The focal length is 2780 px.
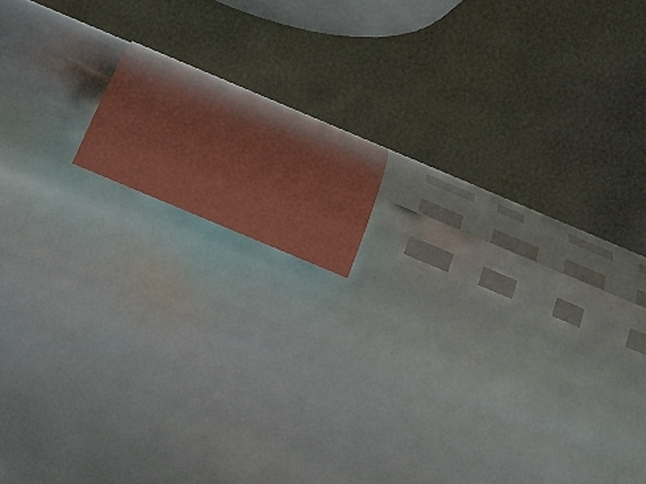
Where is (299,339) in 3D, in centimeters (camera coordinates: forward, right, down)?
(66.5, -0.6, 2.3)

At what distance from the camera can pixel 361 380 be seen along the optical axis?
2.182ft

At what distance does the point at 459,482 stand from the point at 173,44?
30.1cm

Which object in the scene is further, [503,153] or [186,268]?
[503,153]

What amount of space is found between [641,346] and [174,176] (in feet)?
0.399

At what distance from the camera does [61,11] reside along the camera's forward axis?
3.071 feet

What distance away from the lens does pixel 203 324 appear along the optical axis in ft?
2.175

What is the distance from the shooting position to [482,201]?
0.705 metres

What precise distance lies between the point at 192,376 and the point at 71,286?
0.118ft

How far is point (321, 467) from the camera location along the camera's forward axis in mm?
667

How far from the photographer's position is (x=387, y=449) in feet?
2.184

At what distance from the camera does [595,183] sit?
2.941ft

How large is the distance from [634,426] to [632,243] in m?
0.217

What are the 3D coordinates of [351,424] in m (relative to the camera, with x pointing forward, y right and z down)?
(0.665, 0.007, 0.044)

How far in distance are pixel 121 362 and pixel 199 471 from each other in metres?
0.033

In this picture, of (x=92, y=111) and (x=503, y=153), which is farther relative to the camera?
(x=503, y=153)

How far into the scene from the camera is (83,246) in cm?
66.2

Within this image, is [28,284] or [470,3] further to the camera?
[470,3]

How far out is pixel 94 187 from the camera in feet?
2.184

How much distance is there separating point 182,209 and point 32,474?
7.6cm

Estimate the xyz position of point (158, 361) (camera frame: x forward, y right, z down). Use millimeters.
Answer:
(663, -39, 28)
